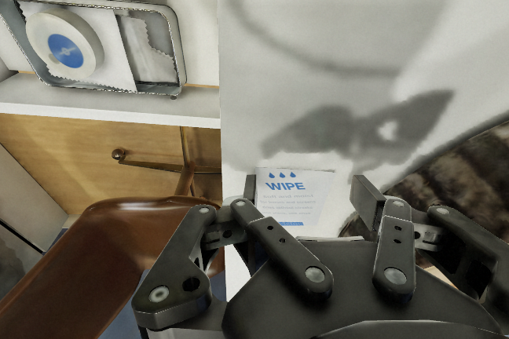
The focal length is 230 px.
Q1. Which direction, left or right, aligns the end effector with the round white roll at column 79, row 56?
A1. Hmm, left.

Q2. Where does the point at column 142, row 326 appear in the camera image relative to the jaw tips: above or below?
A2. The point at column 142, row 326 appears below the jaw tips in the camera image.

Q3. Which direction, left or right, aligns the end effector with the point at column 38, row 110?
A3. Hmm, left.

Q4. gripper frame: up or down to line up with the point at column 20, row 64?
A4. Move the gripper up.

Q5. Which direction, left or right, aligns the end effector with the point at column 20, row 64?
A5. Hmm, left.

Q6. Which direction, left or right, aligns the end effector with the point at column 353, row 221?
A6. Hmm, right.

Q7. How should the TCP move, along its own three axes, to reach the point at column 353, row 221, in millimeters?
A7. You'd move 50 millimeters right, 43 millimeters down and 11 millimeters forward.

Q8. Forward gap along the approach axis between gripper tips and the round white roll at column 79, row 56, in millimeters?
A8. Approx. 82 millimeters.

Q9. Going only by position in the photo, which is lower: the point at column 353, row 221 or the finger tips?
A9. In the photo, the point at column 353, row 221 appears lower than the finger tips.

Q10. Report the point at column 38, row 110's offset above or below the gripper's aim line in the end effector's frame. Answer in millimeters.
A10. The gripper's vertical error to the point at column 38, row 110, expressed in its own frame, is 41 millimeters up.

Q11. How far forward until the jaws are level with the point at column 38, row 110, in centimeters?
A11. Estimated 7.9 centimeters.

